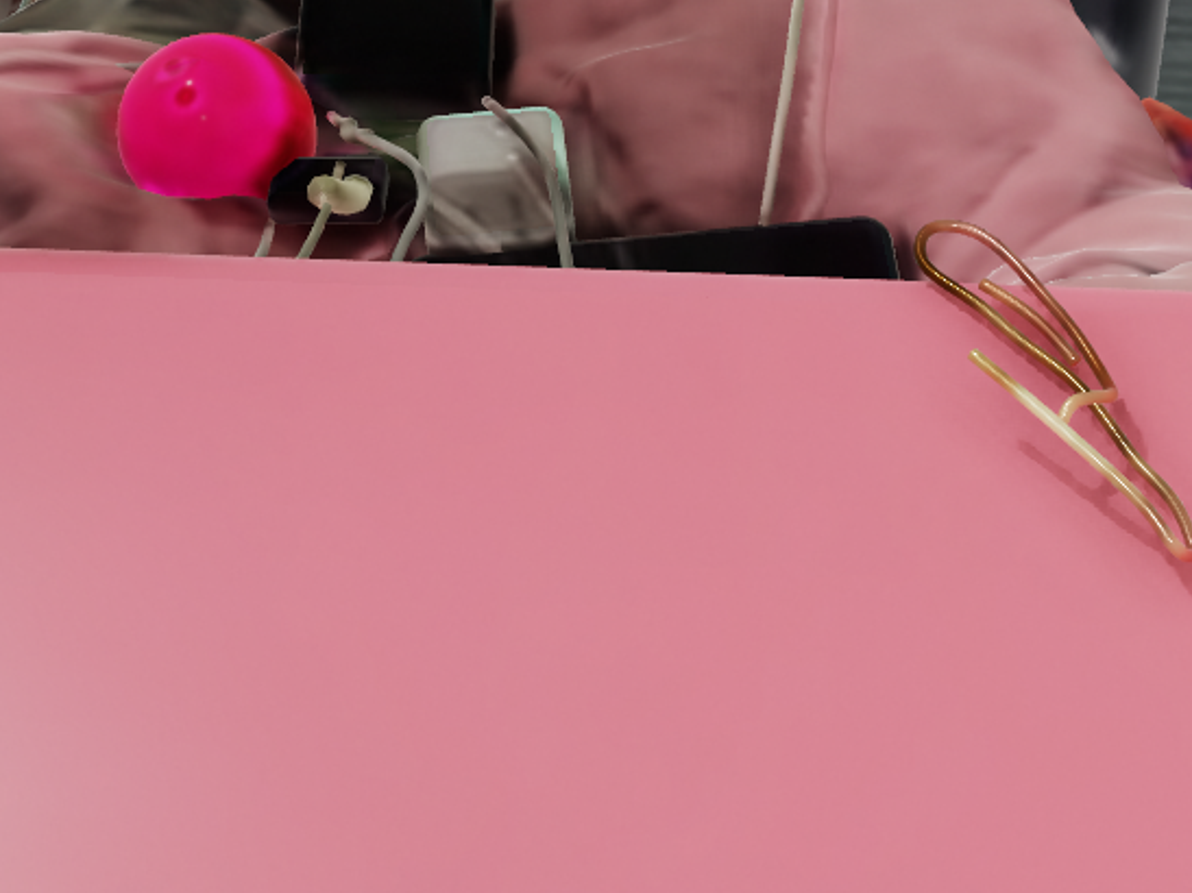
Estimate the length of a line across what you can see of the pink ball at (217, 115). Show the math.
True span ≈ 5.4 cm
Opposite edges: (118, 113), (315, 118)
Span in pixels = √((315 - 118)² + (118 - 113)²) = 197 px
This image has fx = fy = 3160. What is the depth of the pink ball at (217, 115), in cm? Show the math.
Distance = focal length × true span / span in pixels = 3160 × 5.4 / 197 = 86.6 cm
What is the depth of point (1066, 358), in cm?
43.4
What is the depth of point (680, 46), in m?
0.902
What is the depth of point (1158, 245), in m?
0.843
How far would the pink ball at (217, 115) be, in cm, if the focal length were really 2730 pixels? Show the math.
Distance = focal length × true span / span in pixels = 2730 × 5.4 / 197 = 74.8 cm
